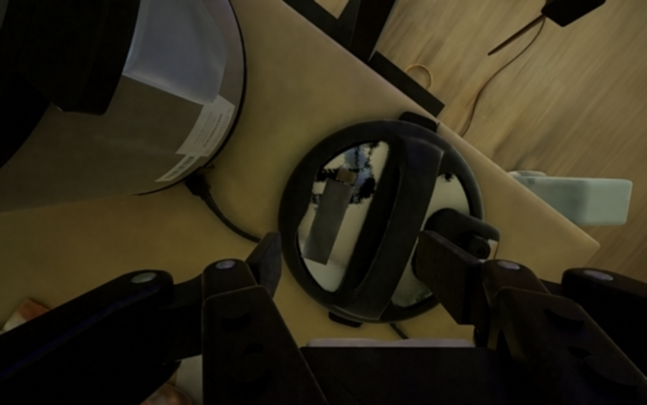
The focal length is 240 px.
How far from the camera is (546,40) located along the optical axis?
38.25 inches

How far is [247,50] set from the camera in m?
0.286

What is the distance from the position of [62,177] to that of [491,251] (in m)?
0.376

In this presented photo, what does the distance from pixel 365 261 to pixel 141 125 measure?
230mm

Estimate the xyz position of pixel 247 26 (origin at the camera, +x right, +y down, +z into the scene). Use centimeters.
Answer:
(-9.1, -21.0, 28.2)

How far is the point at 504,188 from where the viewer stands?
12.39 inches

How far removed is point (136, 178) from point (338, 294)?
23.1cm

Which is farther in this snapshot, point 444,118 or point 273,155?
point 444,118

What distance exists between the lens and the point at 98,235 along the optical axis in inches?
12.56

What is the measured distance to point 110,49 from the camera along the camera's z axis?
0.269 feet

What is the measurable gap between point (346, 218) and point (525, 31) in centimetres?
42.4

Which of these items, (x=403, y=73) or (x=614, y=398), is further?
(x=403, y=73)

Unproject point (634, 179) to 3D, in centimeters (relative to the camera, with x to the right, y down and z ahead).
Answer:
(140.3, -10.4, 106.0)

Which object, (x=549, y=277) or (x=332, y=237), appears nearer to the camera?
(x=332, y=237)

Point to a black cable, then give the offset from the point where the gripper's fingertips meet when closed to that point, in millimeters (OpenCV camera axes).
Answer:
(212, 205), offset (-144, -19, 163)

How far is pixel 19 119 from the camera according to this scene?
8.7 cm

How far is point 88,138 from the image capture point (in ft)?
0.385

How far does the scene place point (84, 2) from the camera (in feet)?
0.246
